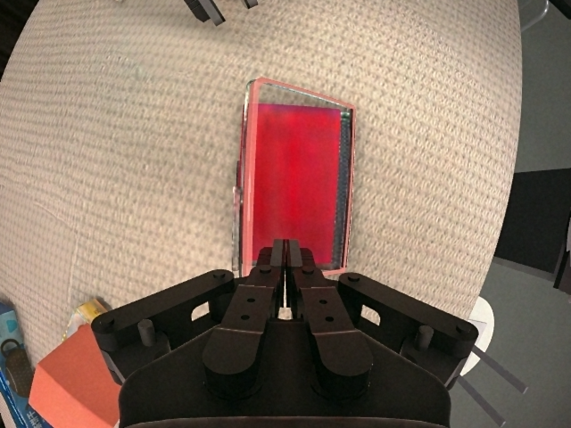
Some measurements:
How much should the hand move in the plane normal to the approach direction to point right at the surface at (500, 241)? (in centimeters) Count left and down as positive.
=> -32.9, 6.5
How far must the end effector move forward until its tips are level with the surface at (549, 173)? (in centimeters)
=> 12.9
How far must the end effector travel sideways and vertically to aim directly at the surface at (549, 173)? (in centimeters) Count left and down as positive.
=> -36.8, -4.9
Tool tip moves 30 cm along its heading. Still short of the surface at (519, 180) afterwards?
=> nope
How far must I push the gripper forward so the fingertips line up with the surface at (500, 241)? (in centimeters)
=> 17.4
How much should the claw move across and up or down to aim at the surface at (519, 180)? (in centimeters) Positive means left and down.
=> -36.4, -2.9
